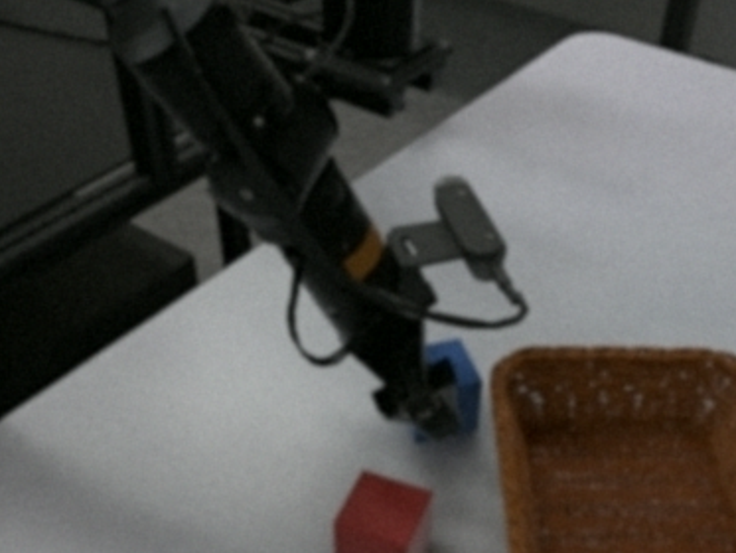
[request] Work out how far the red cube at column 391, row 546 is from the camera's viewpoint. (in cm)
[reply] 55.7cm.
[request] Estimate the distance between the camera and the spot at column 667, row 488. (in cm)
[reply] 63.1cm.
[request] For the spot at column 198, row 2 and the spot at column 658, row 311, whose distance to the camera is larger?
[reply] The spot at column 658, row 311.
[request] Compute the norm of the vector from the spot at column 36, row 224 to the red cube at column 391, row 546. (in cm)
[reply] 46.3cm.
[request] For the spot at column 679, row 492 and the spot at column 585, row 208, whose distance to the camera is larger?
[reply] The spot at column 585, row 208.
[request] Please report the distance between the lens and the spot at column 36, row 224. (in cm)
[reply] 84.8cm.
